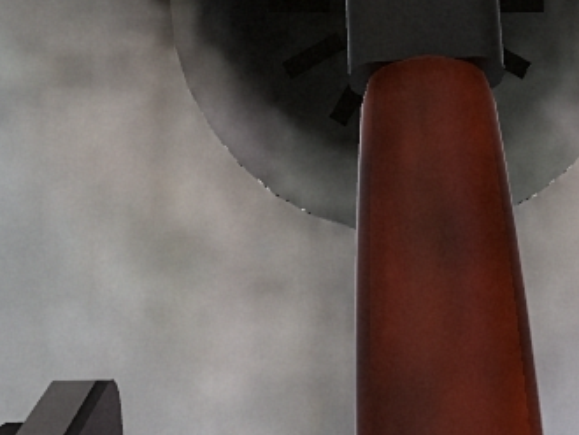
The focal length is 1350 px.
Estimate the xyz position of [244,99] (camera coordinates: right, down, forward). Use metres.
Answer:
(-0.010, -0.027, 0.310)

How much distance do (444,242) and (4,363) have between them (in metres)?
0.129

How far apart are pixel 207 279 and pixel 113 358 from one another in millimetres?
27

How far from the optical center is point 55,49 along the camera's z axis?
12.48 inches

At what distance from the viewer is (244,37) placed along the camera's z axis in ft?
1.033

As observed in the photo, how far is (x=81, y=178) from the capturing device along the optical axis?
310 millimetres

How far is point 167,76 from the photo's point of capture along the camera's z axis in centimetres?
31.5

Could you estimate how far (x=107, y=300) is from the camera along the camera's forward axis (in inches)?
11.94

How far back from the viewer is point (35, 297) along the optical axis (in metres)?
0.304

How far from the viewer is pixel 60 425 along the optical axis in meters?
0.140

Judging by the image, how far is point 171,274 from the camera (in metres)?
0.304

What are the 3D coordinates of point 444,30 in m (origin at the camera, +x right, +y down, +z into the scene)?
(0.027, -0.032, 0.231)

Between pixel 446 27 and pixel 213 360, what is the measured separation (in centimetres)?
10.3

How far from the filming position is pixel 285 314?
0.984ft

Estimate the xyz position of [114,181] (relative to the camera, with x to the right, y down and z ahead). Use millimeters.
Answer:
(-40, -8, 310)
